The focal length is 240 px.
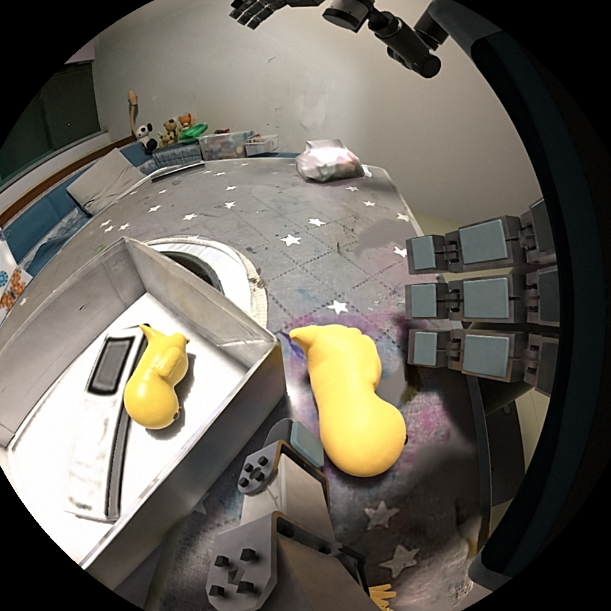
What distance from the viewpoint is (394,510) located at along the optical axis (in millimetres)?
100

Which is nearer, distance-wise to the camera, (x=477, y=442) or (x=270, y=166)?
(x=477, y=442)

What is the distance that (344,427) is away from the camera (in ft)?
0.33

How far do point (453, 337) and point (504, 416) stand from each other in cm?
60.3

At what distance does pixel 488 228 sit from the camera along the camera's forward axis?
0.10m

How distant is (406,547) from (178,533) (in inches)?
5.62

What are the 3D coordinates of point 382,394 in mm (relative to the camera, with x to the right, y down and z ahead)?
(56, 64, 156)

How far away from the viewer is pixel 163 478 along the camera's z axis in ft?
0.20

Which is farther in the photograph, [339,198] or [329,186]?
[329,186]

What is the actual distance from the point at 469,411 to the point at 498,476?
0.51 m

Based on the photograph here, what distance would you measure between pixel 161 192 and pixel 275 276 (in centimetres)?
41.3

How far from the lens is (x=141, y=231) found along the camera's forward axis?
0.30m

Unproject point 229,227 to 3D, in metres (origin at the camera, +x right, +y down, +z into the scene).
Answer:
(-0.104, -0.107, 0.299)

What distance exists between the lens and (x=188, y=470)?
7.6 centimetres

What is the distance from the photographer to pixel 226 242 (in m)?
0.27

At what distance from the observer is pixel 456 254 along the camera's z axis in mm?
130

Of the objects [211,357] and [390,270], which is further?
[390,270]
